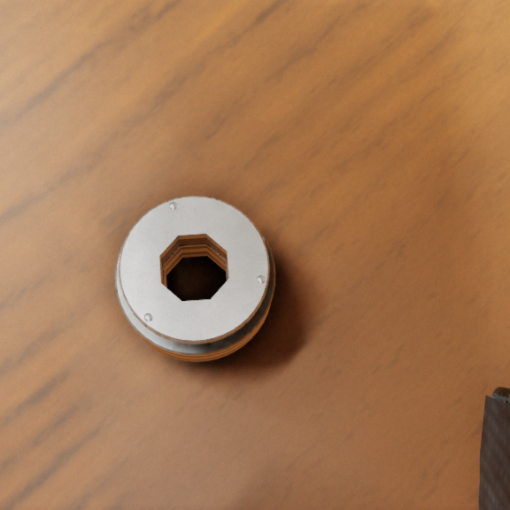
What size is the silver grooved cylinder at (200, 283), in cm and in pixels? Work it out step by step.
Actual size ~ 2.7 cm
Endpoints: (137, 221), (253, 336)
Size in pixels = sqrt((253 - 137)**2 + (336 - 221)**2) = 163 px
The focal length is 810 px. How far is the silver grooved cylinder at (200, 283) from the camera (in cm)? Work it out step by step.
Distance = focal length * actual size / size in pixels = 810 * 2.7 / 163 = 13.4 cm
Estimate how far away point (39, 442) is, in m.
0.139
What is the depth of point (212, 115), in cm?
15.4
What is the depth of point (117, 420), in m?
0.140
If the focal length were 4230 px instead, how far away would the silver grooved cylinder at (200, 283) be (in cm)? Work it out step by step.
Distance = focal length * actual size / size in pixels = 4230 * 2.7 / 163 = 70.1 cm
